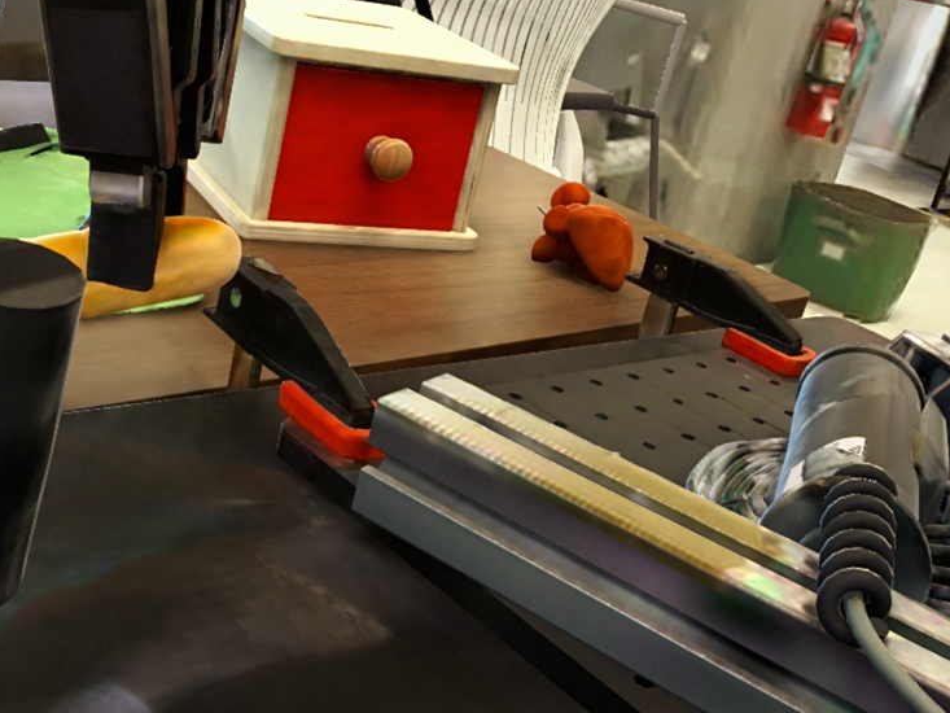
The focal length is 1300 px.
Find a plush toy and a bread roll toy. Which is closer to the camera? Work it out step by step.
Plush toy: at (602, 244), depth: about 74.0 cm
Bread roll toy: at (204, 268), depth: about 40.2 cm
Compare the depths: 40.2 < 74.0
Closer: bread roll toy
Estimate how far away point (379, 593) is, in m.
0.387
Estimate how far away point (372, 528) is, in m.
0.418
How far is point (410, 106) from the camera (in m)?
0.710
